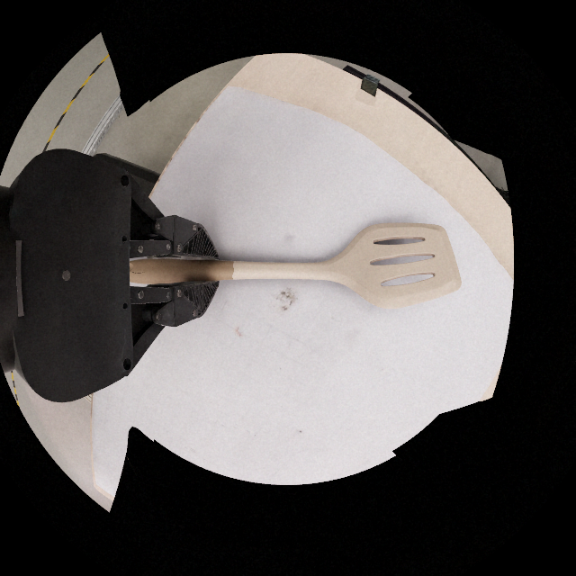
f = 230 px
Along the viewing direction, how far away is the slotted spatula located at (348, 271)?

Roughly 185mm.

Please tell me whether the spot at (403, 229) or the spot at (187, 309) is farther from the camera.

The spot at (403, 229).

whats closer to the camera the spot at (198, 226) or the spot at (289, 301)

The spot at (198, 226).

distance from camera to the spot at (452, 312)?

Roughly 214mm.

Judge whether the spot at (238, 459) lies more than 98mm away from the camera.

Yes.

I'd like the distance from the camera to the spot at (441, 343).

Roughly 218mm.

